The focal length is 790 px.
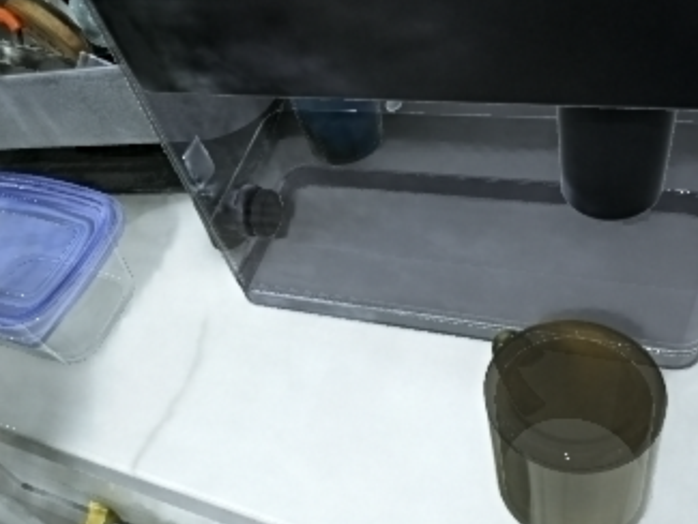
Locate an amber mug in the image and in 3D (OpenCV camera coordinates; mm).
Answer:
(572, 396), at (89, 55, 336)

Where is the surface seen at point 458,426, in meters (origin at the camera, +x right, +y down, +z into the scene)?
(0.056, 0.087, 0.431)

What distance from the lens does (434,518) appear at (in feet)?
1.318

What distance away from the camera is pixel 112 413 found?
1.567 feet

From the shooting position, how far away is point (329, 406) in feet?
1.486

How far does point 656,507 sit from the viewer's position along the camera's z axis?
0.387 m

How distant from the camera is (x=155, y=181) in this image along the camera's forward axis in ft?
1.970

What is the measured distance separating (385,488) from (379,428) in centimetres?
3.5

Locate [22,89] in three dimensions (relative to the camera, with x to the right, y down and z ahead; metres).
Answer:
(-0.221, -0.117, 0.515)

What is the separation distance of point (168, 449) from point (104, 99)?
0.231 m

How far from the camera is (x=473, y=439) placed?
0.425 metres

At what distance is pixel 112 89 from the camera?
0.501m

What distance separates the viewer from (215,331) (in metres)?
0.503

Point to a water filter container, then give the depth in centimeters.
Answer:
(634,59), 28.5 centimeters
